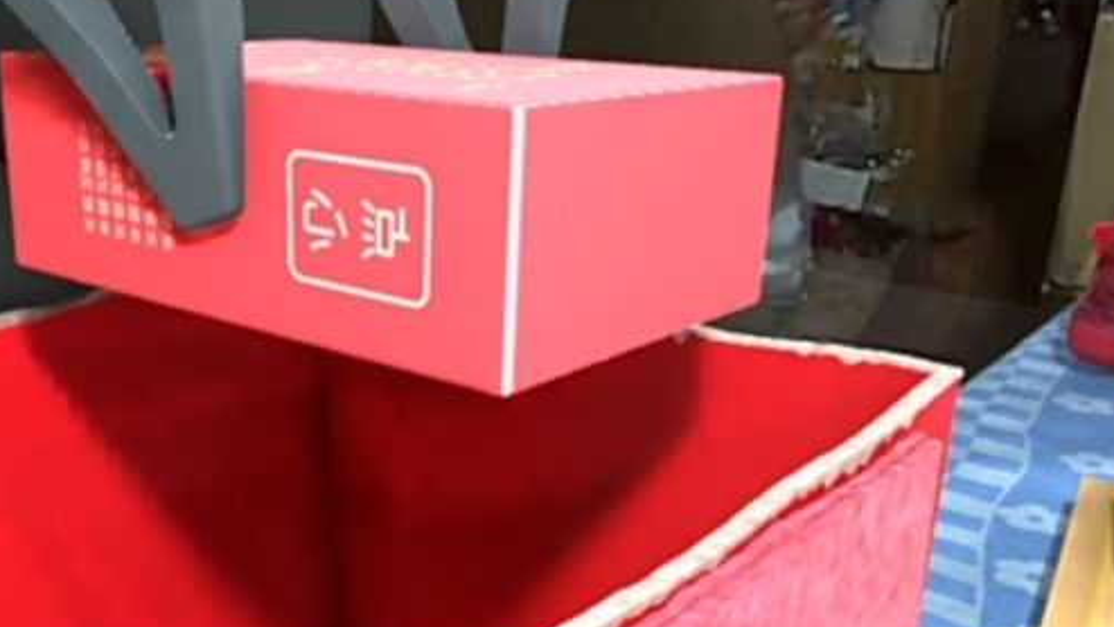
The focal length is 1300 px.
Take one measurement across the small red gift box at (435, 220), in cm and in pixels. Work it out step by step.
Real size ~ 13.8 cm
Endpoints: (11, 189), (764, 245)
Apparent size = sqrt((764 - 11)**2 + (245 - 189)**2) = 755 px
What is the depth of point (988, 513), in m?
0.551
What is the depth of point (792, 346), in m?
0.272
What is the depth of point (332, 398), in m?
0.370
